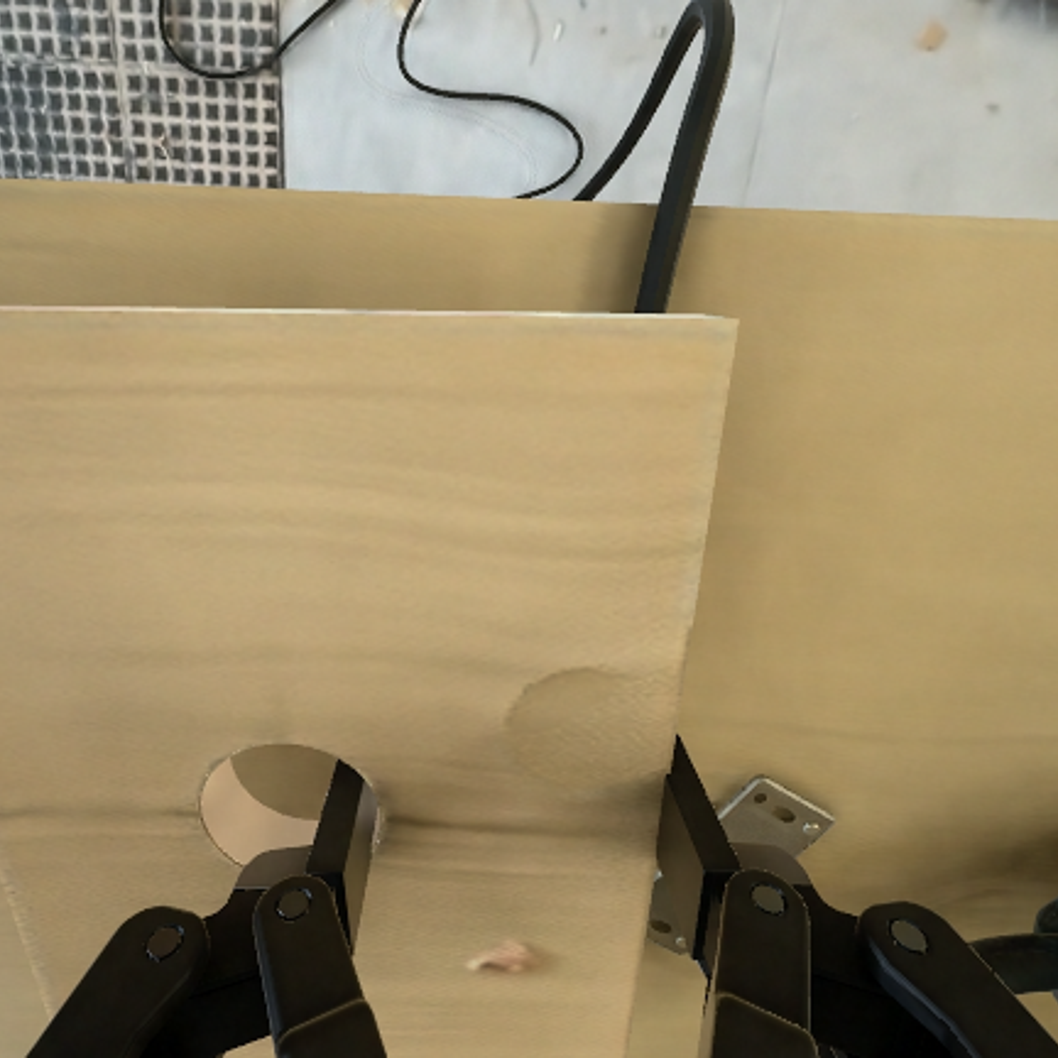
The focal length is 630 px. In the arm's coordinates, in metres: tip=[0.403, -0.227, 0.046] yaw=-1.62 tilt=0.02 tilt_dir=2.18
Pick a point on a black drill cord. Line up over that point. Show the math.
Black drill cord: at (667, 221)
Going straight down, the gripper lands at: (504, 649)
Error right in the picture: about 0.033 m
Error up in the picture: about 0.117 m
Picture right, in the arm's axes = (cos(yaw), sin(yaw)) = (cos(-1.62), sin(-1.62)) = (-0.049, -0.999)
Picture up, in the arm's axes = (-sin(yaw), cos(yaw)) = (0.999, -0.049)
Move = error right * picture right + error up * picture up = 0.033 * (-0.049, -0.999) + 0.117 * (0.999, -0.049) = (0.115, -0.039) m
Goal = tip + move = (0.403, -0.227) + (0.115, -0.039) = (0.518, -0.266) m
Distance to move = sqrt(0.115^2 + (-0.039)^2) = 0.121 m
Lined up already (within 0.02 m)? 0.121 >= 0.02, so no
